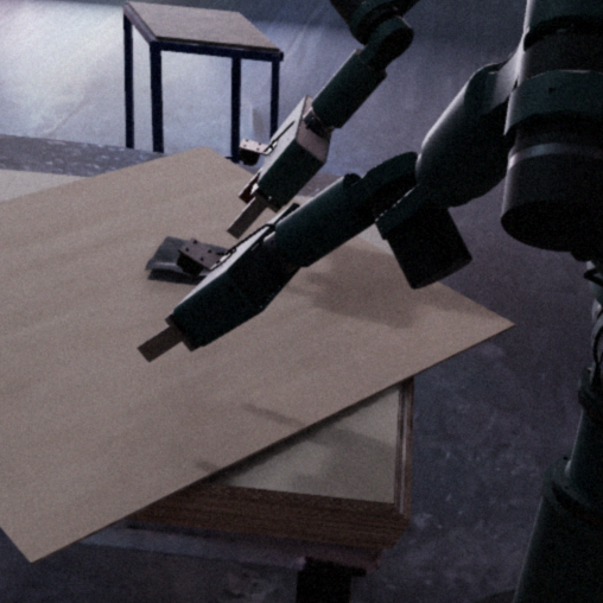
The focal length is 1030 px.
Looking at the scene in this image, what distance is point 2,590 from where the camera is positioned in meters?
2.037

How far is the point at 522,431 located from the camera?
2560 millimetres

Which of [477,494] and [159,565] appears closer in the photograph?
[159,565]

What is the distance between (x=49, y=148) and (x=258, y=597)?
96.0 cm

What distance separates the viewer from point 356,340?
1.156 meters

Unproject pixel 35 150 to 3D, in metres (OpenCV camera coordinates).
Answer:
(-0.454, -0.258, 1.762)

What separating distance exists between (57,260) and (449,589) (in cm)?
120.0

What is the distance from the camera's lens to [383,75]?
1.170m

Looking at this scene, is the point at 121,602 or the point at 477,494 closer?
the point at 121,602

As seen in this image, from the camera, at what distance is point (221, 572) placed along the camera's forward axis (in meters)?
2.106

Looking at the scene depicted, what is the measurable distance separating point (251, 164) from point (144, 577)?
1.137 m

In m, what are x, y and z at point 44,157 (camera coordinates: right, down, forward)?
(-0.432, -0.242, 1.739)

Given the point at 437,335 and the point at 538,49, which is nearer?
the point at 538,49

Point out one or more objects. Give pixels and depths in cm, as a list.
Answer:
- stool [176, 30]: 308.7 cm
- plywood sheet [322, 462]: 98.7 cm

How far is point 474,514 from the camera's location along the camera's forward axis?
7.522 feet

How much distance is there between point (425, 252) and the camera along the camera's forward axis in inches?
31.15

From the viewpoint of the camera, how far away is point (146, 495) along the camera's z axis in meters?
0.923

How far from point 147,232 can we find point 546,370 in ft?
5.596
